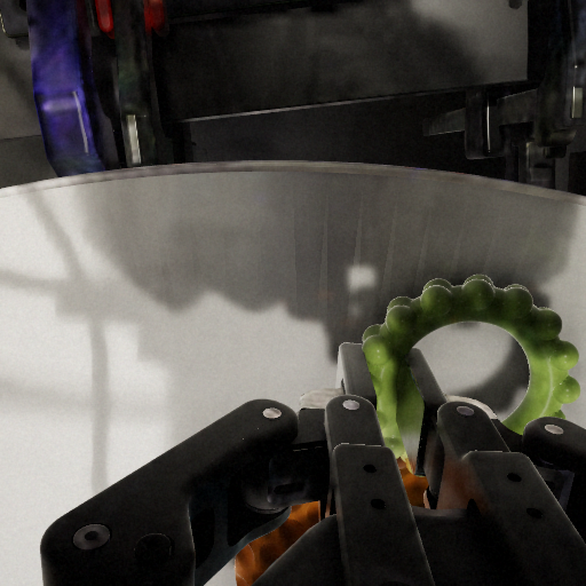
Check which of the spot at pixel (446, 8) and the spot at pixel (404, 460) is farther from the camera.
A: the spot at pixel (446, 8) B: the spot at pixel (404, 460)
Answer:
A
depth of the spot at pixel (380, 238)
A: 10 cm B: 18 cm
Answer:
B
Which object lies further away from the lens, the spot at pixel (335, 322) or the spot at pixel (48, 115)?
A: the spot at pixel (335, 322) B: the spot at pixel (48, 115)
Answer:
B
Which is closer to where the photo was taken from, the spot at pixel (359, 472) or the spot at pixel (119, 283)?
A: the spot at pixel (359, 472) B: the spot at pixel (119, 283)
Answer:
A
